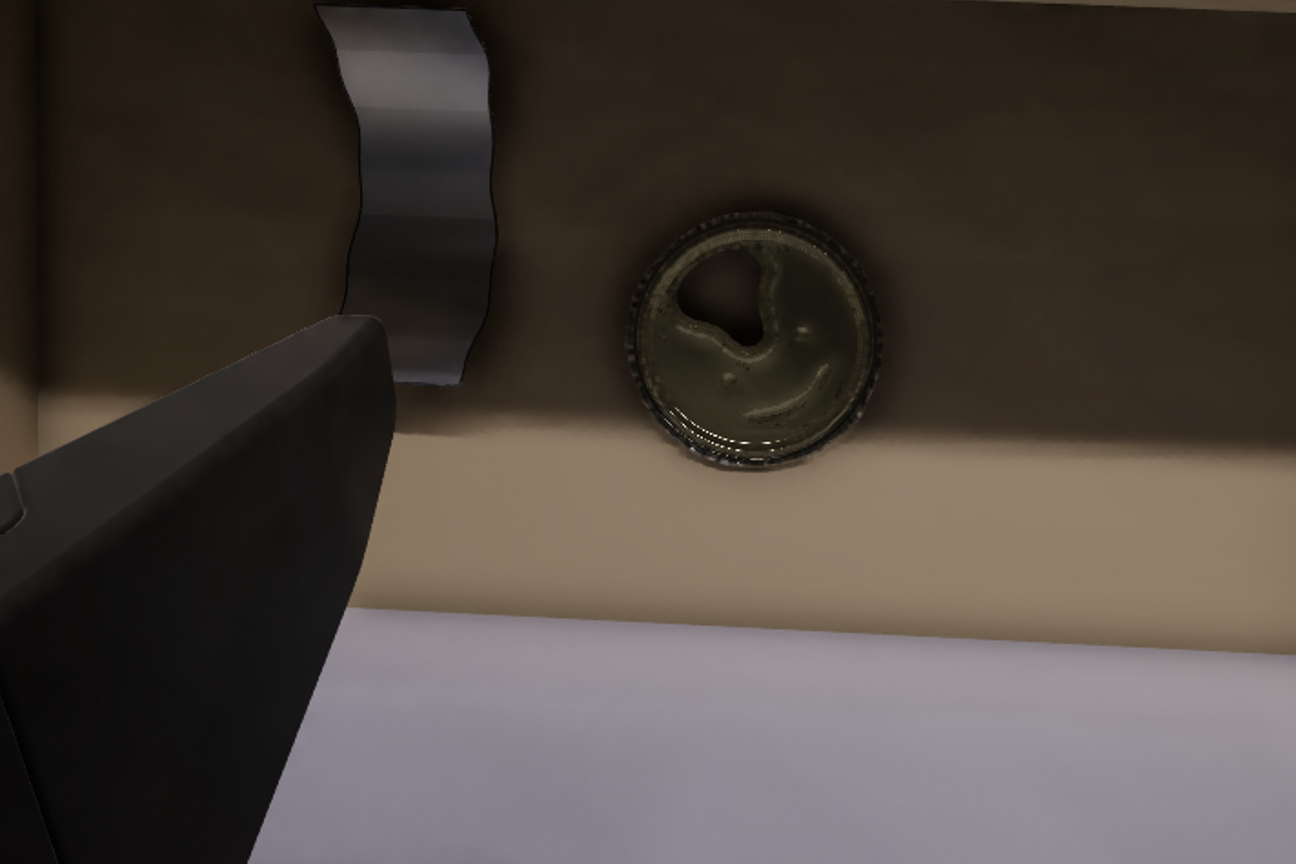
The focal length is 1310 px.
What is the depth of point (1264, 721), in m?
0.245
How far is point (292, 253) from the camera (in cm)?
27.9
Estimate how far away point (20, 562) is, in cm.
6.7
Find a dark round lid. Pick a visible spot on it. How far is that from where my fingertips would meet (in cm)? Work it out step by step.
Where the fingertips would meet: pixel (864, 370), depth ~ 11.5 cm
Dark round lid: pixel (692, 379), depth ~ 27.5 cm
Forward = object depth - fingertip depth = 27.5 - 11.5 = 16.0 cm
Right of the fingertips ~ -2.9 cm
Down from the fingertips ~ 1.2 cm
Straight-line distance = sqrt(forward**2 + right**2 + down**2) = sqrt(16.0**2 + (-2.9)**2 + 1.2**2) = 16.3 cm
